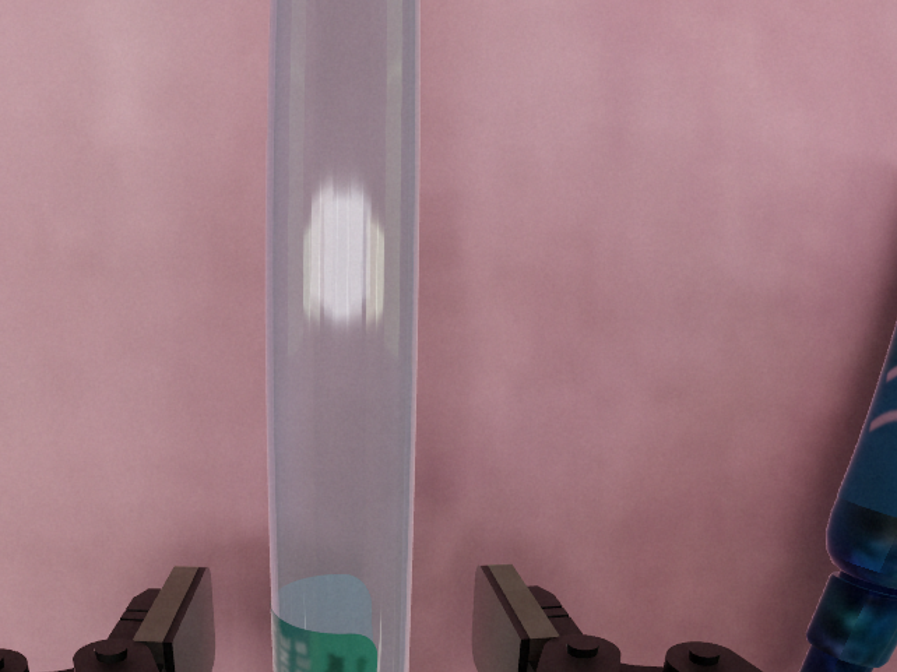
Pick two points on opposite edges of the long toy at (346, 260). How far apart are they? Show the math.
Real span ≈ 2.7 cm
Edge pixels: (265, 260), (418, 261)
Span in pixels = √((418 - 265)² + (261 - 260)²) = 153 px
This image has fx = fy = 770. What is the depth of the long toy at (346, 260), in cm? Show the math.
Depth = focal length · real span / span in pixels = 770 · 2.7 / 153 = 13.6 cm
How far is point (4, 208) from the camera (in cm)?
15.3
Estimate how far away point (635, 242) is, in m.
0.161
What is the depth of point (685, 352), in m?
0.166
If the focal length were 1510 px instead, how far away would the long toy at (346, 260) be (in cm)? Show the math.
Depth = focal length · real span / span in pixels = 1510 · 2.7 / 153 = 26.6 cm
